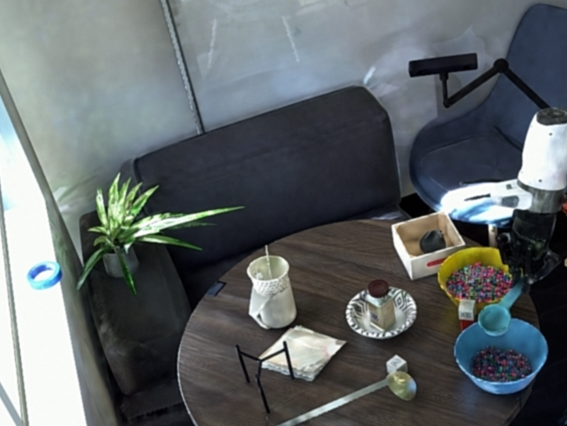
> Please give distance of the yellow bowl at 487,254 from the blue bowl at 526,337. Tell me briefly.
Somewhere around 0.8 feet.
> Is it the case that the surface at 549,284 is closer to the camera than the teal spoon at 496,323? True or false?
False.
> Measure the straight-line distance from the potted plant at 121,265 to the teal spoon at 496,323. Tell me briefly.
About 4.4 feet.
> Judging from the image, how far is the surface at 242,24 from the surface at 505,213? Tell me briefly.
3.6 feet
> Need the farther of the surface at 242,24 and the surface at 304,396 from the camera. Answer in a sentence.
I'd go with the surface at 242,24.
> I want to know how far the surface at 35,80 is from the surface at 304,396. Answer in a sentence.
The distance is about 5.4 feet.
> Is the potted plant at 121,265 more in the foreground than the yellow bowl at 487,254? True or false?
False.
